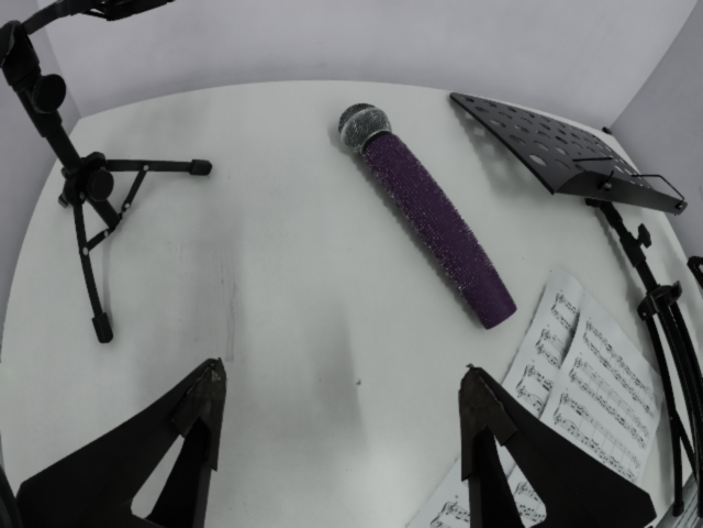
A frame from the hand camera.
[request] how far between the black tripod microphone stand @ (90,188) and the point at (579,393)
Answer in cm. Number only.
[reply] 42.6
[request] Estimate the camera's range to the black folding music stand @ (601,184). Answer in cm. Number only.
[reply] 21.0
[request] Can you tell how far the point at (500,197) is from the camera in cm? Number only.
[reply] 30.1
